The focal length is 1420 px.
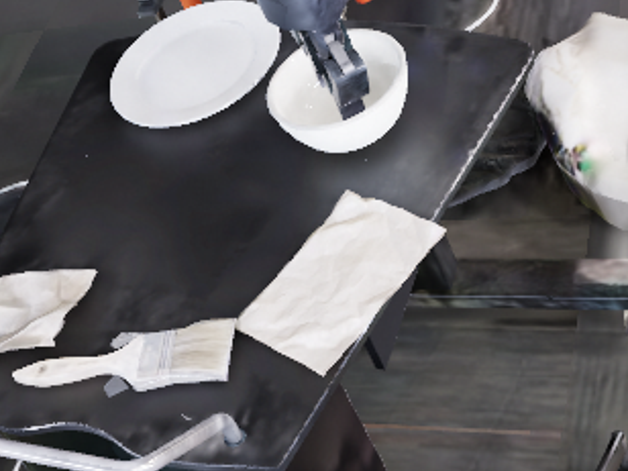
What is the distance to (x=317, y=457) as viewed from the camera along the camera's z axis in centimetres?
120.6

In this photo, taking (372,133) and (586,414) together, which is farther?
(586,414)

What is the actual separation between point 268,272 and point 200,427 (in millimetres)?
198

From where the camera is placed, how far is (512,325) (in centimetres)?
205.5

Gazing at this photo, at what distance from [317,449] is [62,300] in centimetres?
27.3

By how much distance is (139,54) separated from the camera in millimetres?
1517

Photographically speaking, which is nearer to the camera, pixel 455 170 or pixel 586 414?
pixel 455 170

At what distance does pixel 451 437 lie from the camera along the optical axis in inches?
77.25

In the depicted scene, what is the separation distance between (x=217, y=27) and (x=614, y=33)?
87.4cm

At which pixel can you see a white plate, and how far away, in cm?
(217, 58), 147.5 cm

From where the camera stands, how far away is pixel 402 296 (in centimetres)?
132.9

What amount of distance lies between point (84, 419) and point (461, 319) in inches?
38.56

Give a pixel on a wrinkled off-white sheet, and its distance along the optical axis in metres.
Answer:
(335, 294), 1.195 metres

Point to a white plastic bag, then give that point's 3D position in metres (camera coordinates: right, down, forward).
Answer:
(612,98), at (0.431, -0.201, 2.129)

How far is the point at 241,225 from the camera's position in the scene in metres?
1.30

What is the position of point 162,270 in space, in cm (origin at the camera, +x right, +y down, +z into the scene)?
(-13.8, 3.2, 129.1)

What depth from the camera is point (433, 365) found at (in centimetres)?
205.2

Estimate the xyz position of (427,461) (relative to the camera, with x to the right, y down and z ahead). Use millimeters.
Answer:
(147, 299, 1949)

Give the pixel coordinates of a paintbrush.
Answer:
(200, 357)

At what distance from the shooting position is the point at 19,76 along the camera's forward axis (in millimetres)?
2909
